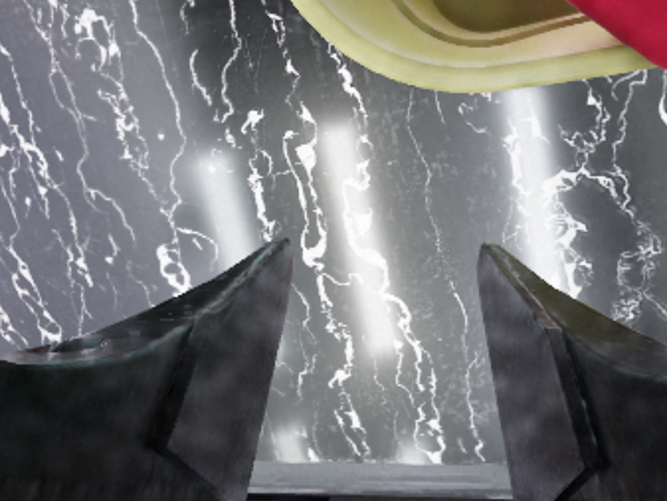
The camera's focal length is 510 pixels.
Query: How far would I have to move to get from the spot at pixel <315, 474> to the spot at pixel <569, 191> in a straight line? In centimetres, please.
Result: 33.1 centimetres
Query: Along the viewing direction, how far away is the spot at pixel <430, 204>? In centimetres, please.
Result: 34.7 centimetres
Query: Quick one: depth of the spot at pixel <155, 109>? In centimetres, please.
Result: 39.9 centimetres
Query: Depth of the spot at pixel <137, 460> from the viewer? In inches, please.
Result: 3.0 inches
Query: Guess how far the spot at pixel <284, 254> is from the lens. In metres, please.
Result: 0.140 metres
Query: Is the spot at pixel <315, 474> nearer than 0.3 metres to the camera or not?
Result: No
